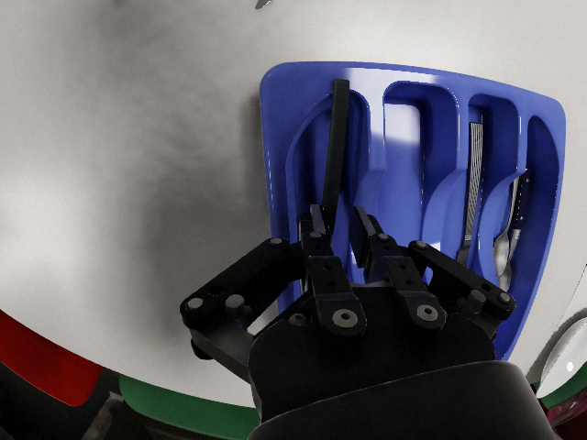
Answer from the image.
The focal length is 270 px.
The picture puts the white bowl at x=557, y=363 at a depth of 31 centimetres.
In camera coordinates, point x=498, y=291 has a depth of 9 centimetres.
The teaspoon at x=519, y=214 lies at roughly 21 centimetres from the camera.
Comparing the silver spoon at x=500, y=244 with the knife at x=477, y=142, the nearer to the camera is the knife.
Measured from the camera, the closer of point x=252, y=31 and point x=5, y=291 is point x=252, y=31.
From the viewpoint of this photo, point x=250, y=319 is 9 centimetres away.
